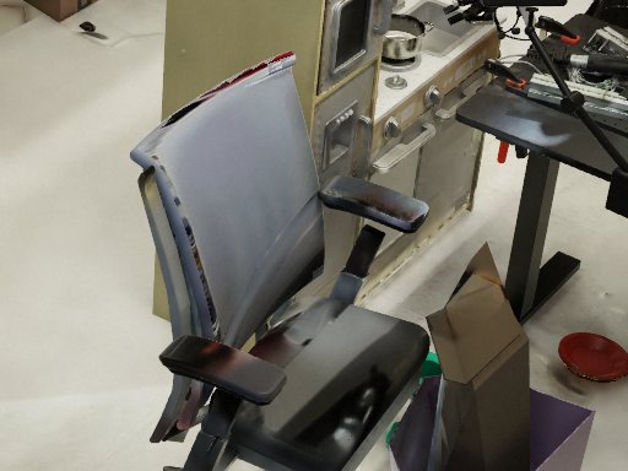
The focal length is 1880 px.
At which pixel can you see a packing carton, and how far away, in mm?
(491, 342), 3666 mm

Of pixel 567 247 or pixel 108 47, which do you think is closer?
pixel 567 247

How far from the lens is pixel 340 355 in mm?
3622

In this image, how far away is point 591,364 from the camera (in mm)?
4472

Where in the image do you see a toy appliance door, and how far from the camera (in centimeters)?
(346, 48), 398.1 centimeters

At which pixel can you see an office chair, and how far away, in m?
(351, 358), 3.616 m

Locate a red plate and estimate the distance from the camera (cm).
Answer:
(572, 348), 450.5 cm

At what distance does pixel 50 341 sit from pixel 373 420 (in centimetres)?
116.0

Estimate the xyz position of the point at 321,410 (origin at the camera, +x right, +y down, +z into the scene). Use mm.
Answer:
(15, 323, 3485)

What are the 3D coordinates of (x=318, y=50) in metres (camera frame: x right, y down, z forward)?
(0.009, -0.380, 3.875)

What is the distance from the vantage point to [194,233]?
3.302 meters

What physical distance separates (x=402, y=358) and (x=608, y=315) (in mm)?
1191

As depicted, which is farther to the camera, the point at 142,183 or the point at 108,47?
the point at 108,47

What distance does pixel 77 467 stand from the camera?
13.348 feet

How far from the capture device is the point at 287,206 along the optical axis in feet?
11.803

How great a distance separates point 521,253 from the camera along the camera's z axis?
447.2 cm

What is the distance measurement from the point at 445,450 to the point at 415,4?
1.348 meters

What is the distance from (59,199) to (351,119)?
1.059 m

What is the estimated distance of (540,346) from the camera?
4555 mm

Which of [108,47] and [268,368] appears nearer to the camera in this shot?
[268,368]

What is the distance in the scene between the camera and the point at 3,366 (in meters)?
4.325
